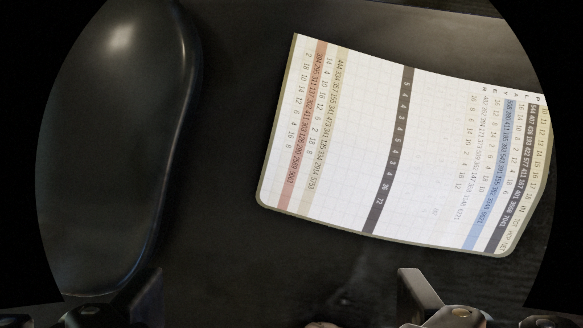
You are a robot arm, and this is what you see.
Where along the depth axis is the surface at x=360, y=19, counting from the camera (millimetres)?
I'd say 281 millimetres.
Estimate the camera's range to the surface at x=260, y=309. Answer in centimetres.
The surface at x=260, y=309 sits about 30.1 centimetres away.
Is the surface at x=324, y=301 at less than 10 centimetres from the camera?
no
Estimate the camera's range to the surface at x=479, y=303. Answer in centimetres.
Approximately 30.2 centimetres.
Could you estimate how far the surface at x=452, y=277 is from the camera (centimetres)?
It's about 30.0 centimetres away.
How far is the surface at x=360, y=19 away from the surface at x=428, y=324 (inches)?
My estimate is 7.8 inches.
